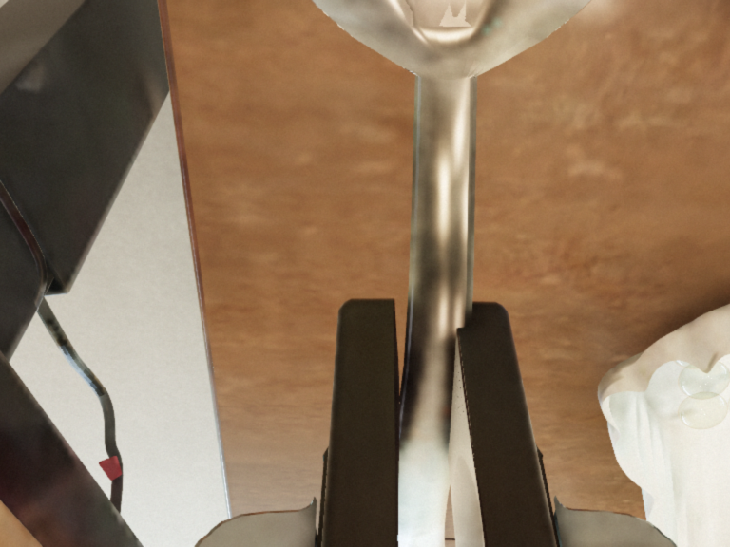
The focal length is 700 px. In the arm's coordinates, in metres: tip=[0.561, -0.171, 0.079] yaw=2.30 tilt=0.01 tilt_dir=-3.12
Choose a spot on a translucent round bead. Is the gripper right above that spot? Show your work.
Translucent round bead: pixel (714, 412)
Spot straight below the gripper: (403, 22)
Gap right in the picture ≈ 0.116 m
Gap up in the picture ≈ -0.143 m
Picture right, in the arm's axes = (cos(yaw), sin(yaw)) = (cos(2.30), sin(2.30)) = (-0.666, 0.746)
Picture up, in the arm's axes = (-sin(yaw), cos(yaw)) = (-0.746, -0.666)
Move = gap right × picture right + gap up × picture up = 0.116 × (-0.666, 0.746) + (-0.143) × (-0.746, -0.666) = (0.029, 0.182) m
Goal = tip + move = (0.561, -0.171) + (0.029, 0.182) = (0.590, 0.011) m
Distance to move = √(0.029² + 0.182²) = 0.184 m
Lined up (within 0.02 m)? 0.184 ≥ 0.02, so no
